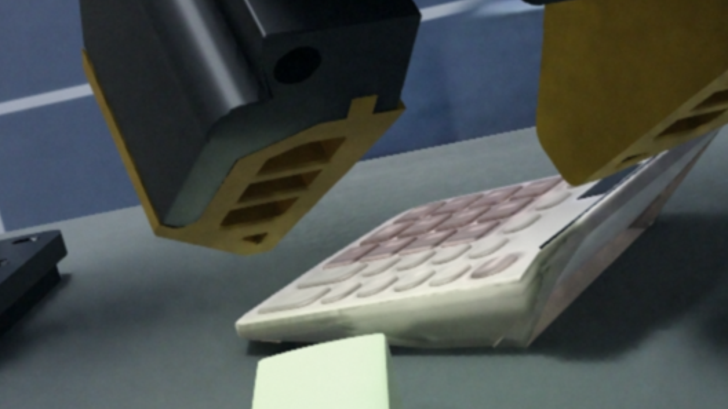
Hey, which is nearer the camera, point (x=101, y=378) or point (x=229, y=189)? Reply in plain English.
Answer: Point (x=229, y=189) is closer to the camera.
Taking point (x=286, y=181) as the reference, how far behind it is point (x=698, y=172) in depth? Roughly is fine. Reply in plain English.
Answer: About 34 cm.
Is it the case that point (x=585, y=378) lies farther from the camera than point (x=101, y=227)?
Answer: No
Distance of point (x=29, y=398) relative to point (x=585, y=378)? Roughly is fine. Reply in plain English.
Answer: About 19 cm, straight-line.
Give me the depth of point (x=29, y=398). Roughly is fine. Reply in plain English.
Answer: Point (x=29, y=398) sits about 46 cm away.
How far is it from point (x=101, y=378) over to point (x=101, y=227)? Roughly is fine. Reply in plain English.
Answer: Best guess: 23 cm.
